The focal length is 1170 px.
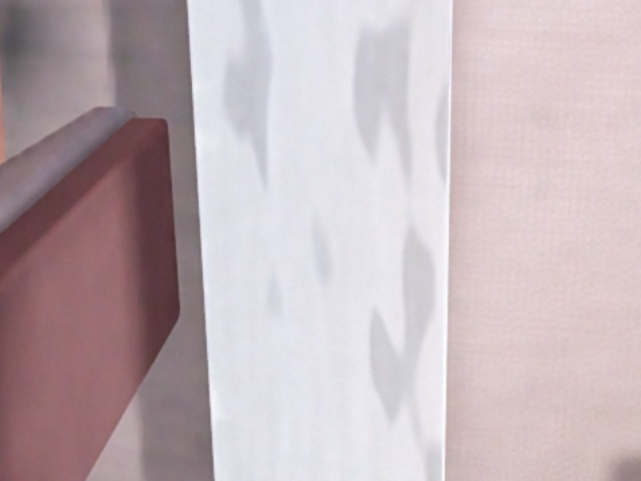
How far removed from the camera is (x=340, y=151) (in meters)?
0.20

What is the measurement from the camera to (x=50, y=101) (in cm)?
22.3

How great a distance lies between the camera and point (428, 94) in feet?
0.63

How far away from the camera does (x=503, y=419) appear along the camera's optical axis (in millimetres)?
234

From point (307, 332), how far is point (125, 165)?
121 millimetres

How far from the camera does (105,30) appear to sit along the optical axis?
0.22m

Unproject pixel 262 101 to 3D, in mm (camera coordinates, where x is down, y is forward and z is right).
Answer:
(-23, 196, -10)

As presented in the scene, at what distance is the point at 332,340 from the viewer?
0.21 m

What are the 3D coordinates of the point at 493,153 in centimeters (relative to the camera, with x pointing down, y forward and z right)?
(-1.6, 21.6, 3.2)

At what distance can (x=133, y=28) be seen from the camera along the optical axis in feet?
0.71

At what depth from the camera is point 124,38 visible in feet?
0.71

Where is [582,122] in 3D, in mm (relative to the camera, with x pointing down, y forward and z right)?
(-22, 211, 48)

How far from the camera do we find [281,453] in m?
0.22
